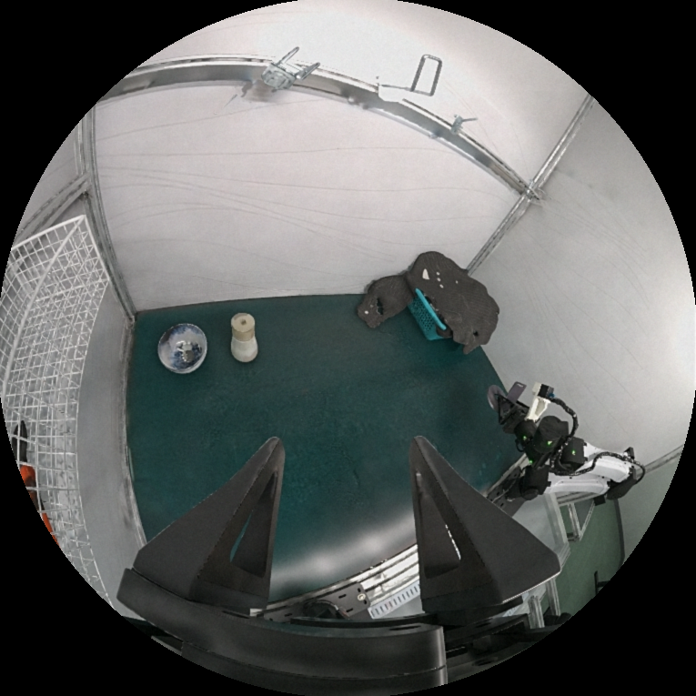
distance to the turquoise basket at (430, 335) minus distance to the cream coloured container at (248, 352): 24 centimetres
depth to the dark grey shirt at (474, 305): 73 centimetres
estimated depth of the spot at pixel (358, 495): 43 centimetres
